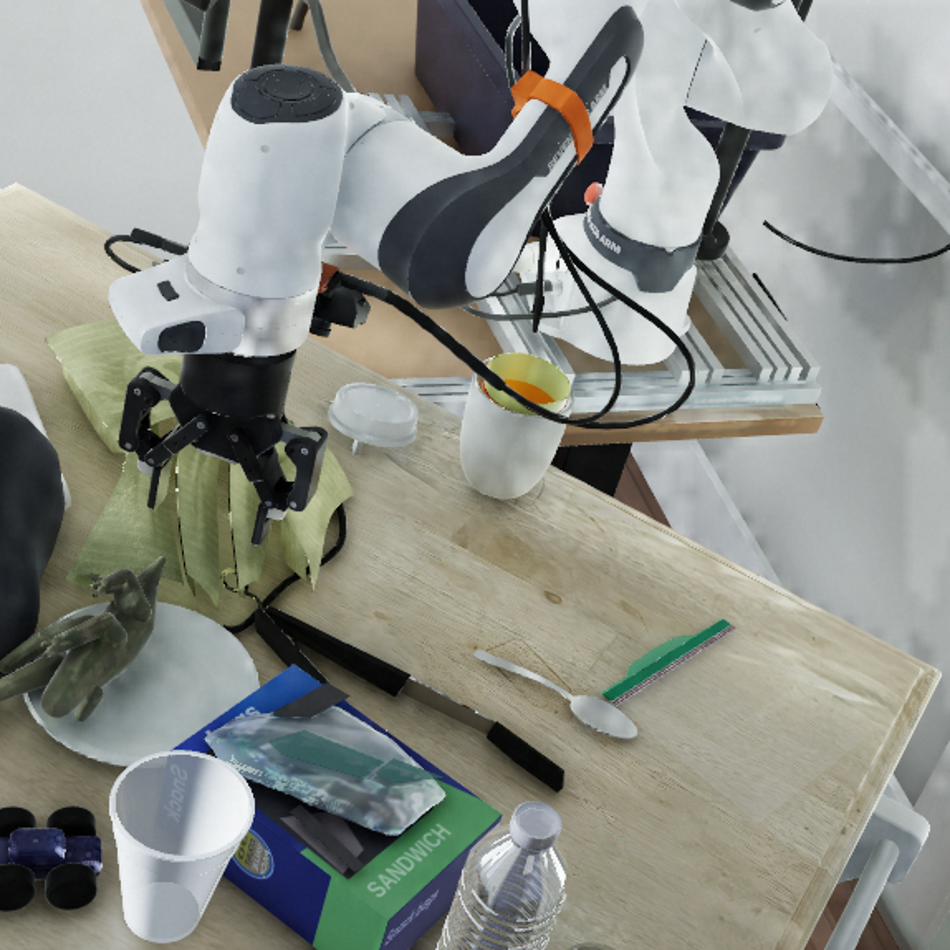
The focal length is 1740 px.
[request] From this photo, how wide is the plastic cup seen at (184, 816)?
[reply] about 3.2 inches
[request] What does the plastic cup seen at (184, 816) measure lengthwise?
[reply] about 4.5 inches
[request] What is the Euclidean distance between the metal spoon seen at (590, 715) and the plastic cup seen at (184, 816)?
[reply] about 14.5 inches
